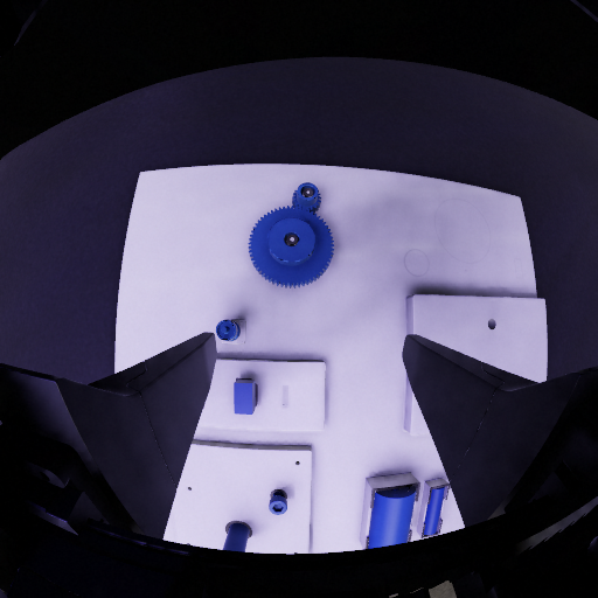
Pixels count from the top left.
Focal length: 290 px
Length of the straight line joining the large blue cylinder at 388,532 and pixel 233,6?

about 914 mm

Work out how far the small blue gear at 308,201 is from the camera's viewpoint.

about 207 mm

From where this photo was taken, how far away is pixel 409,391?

about 201 mm

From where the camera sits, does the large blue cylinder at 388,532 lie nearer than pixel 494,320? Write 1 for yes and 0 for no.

1

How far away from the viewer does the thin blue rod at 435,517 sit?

about 179 mm

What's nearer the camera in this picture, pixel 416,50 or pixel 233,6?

pixel 233,6

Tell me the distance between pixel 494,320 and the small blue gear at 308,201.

about 178 mm

